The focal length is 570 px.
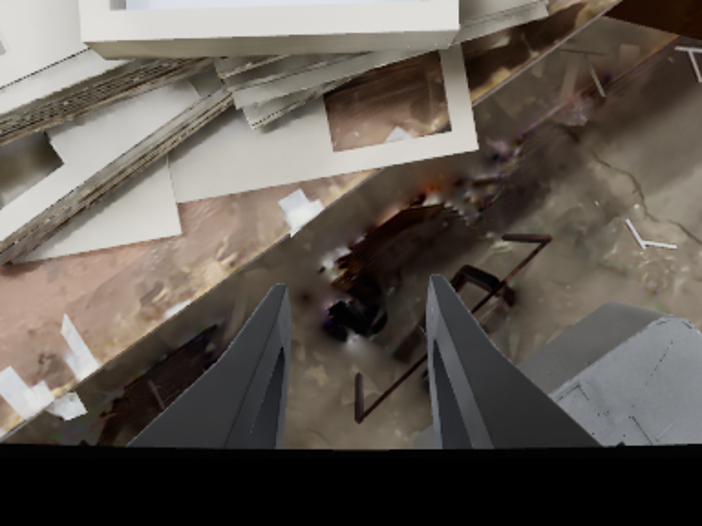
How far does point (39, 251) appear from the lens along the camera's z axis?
0.246 metres

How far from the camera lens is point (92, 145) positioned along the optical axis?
22.5 centimetres

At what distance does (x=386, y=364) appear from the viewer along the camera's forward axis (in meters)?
1.117

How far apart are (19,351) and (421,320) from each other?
908 millimetres

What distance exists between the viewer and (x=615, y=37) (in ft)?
3.539

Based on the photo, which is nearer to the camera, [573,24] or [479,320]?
[573,24]

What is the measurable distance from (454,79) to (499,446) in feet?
0.636

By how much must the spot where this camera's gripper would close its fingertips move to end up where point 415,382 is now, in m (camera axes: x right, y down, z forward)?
(0.126, 0.226, 0.978)

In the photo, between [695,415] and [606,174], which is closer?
[695,415]

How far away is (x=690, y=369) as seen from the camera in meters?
0.854

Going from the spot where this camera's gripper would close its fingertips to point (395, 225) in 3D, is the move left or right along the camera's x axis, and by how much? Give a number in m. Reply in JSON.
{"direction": "right", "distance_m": 0.085}

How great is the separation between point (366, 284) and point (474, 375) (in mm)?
1015

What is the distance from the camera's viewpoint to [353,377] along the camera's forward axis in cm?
111.9

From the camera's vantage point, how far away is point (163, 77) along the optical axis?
22.0 centimetres

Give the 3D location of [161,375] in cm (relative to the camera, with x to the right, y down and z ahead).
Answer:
(-36.9, 22.0, 112.3)

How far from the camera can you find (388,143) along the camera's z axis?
243mm

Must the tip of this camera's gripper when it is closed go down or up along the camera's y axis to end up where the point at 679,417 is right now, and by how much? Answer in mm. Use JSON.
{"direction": "down", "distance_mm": 226}

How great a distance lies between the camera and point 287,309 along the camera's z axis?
138 millimetres

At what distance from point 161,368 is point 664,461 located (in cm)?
118.1

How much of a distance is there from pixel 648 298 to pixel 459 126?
102.1 cm

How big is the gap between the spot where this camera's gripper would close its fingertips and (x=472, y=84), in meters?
0.142

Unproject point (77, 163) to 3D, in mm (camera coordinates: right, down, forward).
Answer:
(-106, -39, 225)

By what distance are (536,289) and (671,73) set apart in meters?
0.485

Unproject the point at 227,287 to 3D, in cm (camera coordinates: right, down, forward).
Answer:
(-23.9, 4.8, 111.3)

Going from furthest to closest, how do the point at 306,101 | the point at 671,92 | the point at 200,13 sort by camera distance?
1. the point at 671,92
2. the point at 306,101
3. the point at 200,13

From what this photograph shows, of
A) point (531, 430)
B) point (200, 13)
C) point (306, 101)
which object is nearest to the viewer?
point (531, 430)
